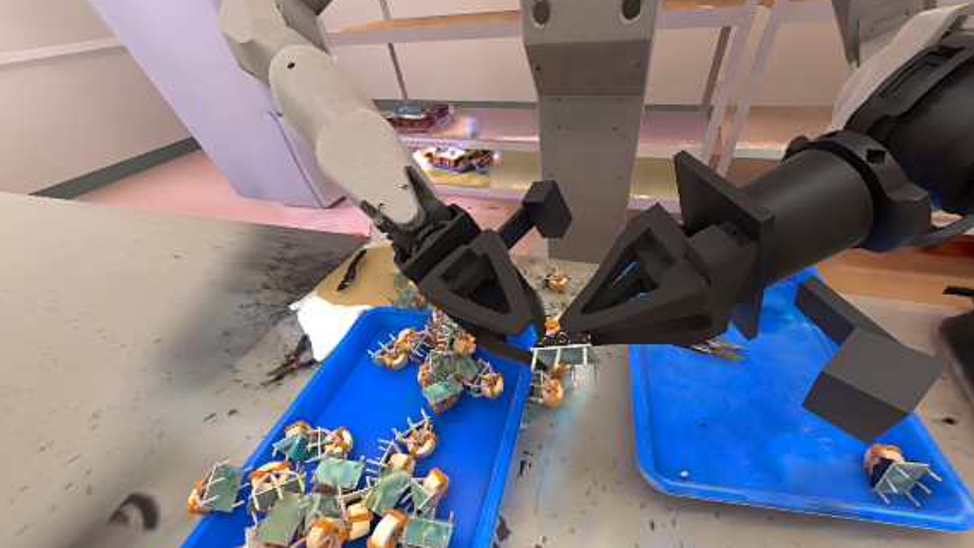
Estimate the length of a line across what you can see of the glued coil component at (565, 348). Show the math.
True span ≈ 3.7 cm
Edges: (530, 348), (593, 348)
Span in pixels = 593 - 530 = 63 px
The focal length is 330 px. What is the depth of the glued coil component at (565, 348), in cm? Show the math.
Distance from the camera = focal length · true span / span in pixels = 330 · 3.7 / 63 = 19.4 cm
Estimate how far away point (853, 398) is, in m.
0.117
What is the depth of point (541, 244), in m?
1.177
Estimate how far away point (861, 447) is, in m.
0.306
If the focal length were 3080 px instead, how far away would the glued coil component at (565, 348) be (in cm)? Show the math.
Distance from the camera = focal length · true span / span in pixels = 3080 · 3.7 / 63 = 180.9 cm
